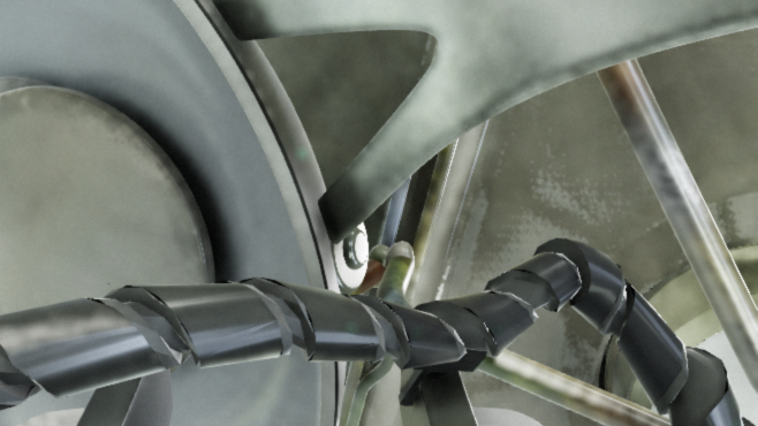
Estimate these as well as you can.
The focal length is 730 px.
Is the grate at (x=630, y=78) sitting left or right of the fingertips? Right for the grate at (x=630, y=78).
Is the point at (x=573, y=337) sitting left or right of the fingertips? Right for the point at (x=573, y=337).
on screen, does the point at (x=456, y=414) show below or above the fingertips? The point at (x=456, y=414) appears below the fingertips in the camera image.
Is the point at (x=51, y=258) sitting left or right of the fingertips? Left for the point at (x=51, y=258).
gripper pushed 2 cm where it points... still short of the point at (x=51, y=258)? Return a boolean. true
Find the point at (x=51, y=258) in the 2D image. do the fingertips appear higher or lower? In the 2D image, the fingertips appear lower than the point at (x=51, y=258).
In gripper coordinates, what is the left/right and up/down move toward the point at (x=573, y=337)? It's 8.1 cm right and 3.1 cm down.
